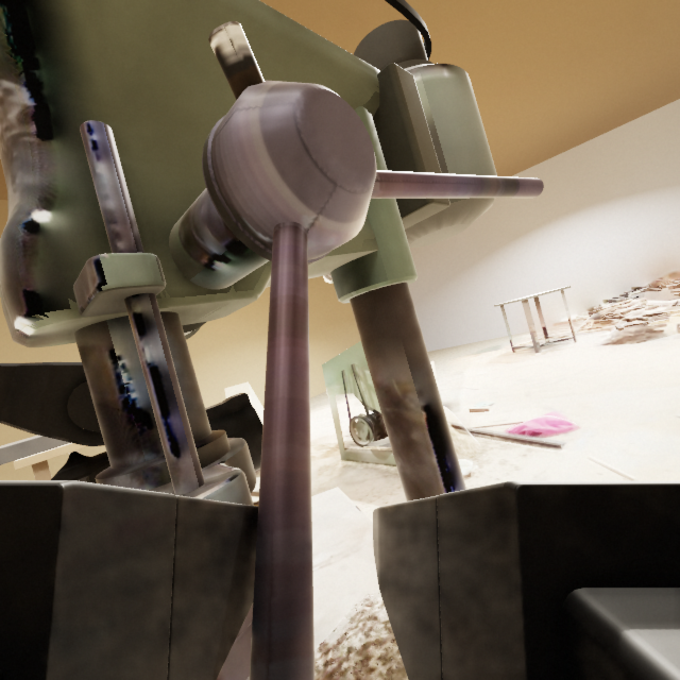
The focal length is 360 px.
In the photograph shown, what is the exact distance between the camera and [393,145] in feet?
1.133

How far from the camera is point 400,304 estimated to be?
330 millimetres

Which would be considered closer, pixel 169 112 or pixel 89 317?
pixel 89 317

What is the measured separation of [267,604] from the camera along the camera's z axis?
0.229 ft

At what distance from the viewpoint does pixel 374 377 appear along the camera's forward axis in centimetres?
34.6

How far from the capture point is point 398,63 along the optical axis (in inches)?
17.16

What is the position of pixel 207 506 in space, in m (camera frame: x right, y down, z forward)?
(-0.022, 0.028, 0.060)

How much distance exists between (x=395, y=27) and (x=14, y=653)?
1.940ft

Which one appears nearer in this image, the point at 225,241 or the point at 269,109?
the point at 269,109

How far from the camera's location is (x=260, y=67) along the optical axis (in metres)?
0.251

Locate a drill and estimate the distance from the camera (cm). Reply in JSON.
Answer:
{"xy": [159, 373], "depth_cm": 14.7}

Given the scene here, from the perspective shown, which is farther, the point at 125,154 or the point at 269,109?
the point at 125,154

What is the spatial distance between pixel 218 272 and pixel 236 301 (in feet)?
0.130

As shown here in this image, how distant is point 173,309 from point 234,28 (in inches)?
4.99

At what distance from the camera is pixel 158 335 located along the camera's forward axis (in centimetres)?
15.0

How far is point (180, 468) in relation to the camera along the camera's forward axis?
0.479 feet

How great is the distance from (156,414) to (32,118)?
0.483ft

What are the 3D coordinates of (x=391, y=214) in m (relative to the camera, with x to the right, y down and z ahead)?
(0.047, -0.114, 0.328)
